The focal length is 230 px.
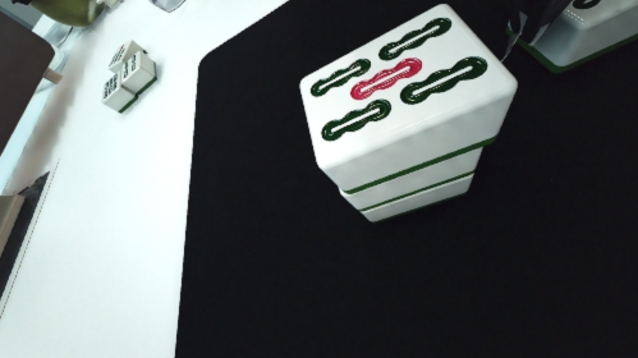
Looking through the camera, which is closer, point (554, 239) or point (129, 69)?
point (554, 239)

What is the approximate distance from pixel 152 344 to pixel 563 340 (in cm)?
19.7

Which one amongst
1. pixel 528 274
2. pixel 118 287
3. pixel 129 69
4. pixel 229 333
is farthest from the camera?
pixel 129 69

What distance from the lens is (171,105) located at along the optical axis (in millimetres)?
252

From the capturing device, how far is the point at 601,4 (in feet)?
0.240

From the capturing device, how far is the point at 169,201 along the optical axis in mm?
191

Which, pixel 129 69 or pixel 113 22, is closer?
pixel 129 69

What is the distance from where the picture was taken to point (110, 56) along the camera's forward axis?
420 mm

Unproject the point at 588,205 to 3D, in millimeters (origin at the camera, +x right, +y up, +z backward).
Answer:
(95, -9, -82)

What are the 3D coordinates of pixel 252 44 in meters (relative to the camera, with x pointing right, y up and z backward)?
(-0.062, 0.127, -0.221)

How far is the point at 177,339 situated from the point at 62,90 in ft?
2.015

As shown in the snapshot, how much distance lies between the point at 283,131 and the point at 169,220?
0.371 feet

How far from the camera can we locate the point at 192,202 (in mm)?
172

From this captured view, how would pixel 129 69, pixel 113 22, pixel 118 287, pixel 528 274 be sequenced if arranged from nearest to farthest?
pixel 528 274 < pixel 118 287 < pixel 129 69 < pixel 113 22

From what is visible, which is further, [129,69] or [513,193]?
[129,69]

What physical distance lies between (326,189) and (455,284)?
0.071m

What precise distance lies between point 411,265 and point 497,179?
0.050 metres

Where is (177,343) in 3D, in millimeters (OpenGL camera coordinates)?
(-79, -91, -132)

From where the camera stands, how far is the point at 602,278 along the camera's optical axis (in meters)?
0.074

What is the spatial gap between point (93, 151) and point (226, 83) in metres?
0.215

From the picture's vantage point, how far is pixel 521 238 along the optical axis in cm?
8.6

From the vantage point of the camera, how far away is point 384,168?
0.201 feet

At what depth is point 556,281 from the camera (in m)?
0.078
